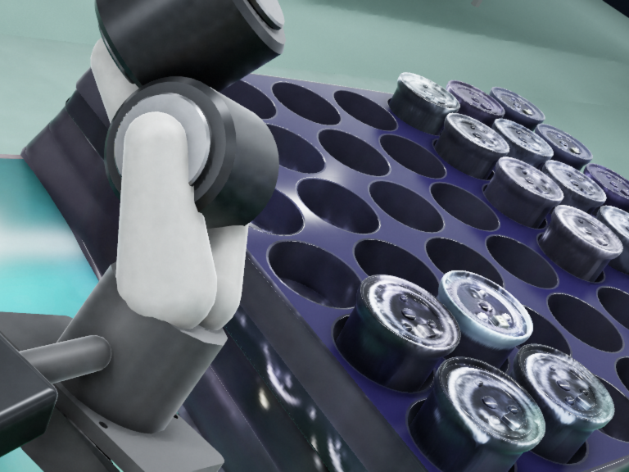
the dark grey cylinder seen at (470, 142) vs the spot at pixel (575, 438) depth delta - 13.0 inches
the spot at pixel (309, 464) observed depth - 23.4 inches
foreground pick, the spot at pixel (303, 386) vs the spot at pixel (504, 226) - the spot at pixel (303, 386)
